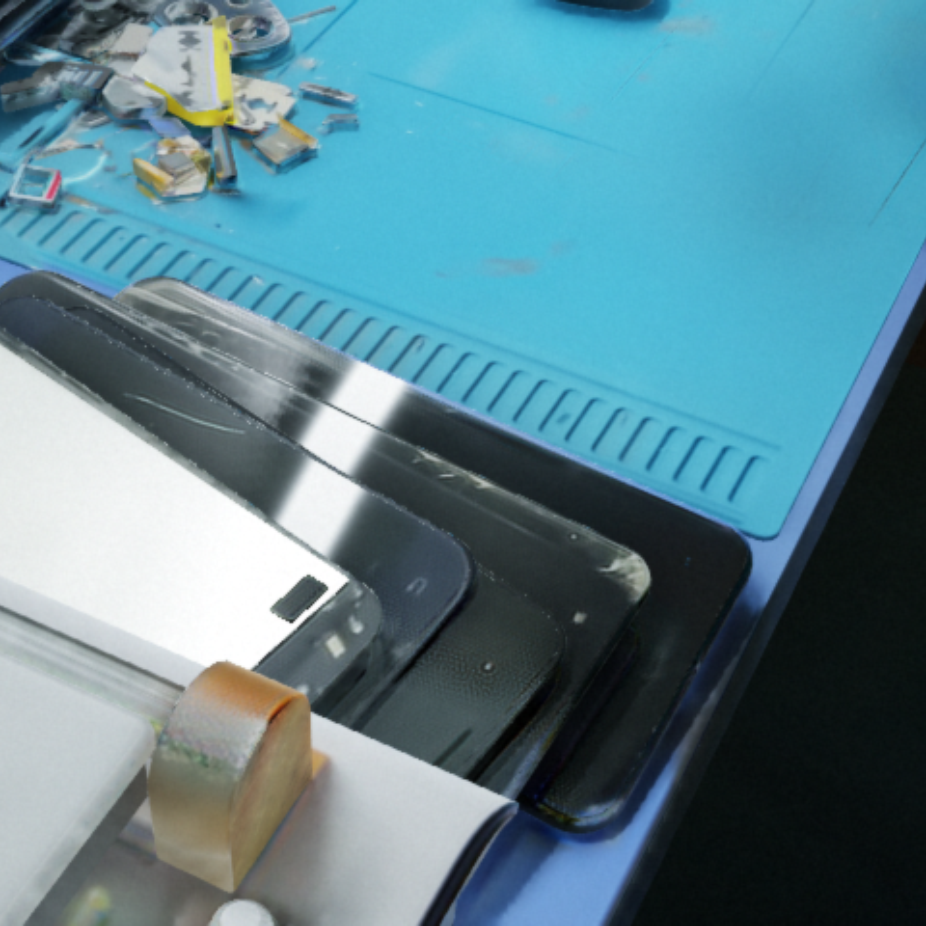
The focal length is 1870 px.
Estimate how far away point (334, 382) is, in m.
0.41
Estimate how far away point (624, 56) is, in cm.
51.6
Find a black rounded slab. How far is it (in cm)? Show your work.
Location: (460, 710)
Edge pixels: (421, 648), (514, 718)
Apparent size = √((514 - 421)² + (718 - 648)²) = 116 px
Physical size ≈ 2.2 cm
Distance from the camera = focal length × physical size / apparent size = 1870 × 2.2 / 116 = 35.5 cm
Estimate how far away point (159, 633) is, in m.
0.33
